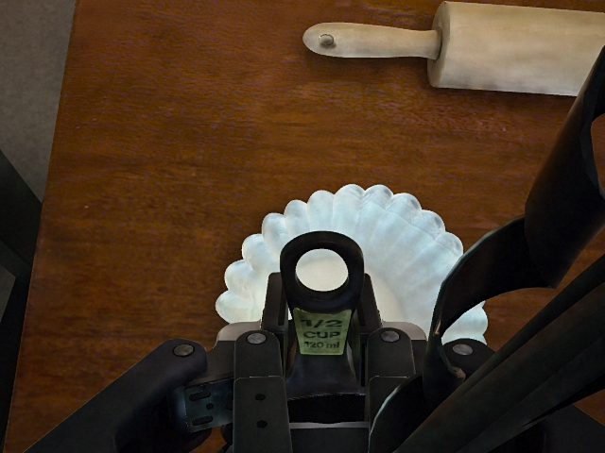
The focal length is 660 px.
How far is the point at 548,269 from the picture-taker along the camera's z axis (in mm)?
61

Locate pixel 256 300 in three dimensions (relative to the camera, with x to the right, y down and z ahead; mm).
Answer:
(-28, 46, 409)

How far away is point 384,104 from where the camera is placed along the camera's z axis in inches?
18.68

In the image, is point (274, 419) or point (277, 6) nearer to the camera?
point (274, 419)

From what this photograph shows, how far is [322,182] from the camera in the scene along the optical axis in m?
0.451

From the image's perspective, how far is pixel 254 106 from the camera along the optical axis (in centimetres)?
46.5

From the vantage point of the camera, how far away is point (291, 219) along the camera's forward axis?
405mm

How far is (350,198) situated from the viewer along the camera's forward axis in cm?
40.5

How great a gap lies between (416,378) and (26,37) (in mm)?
1424

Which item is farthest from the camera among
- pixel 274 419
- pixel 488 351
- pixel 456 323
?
pixel 456 323

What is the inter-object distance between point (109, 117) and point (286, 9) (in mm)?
153

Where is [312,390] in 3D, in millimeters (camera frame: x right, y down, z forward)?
(3, 57, 232)

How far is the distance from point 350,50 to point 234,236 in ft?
0.484

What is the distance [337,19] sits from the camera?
1.622ft

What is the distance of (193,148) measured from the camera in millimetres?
451

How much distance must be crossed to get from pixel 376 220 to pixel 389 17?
0.177 m

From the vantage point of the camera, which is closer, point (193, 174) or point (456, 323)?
point (456, 323)
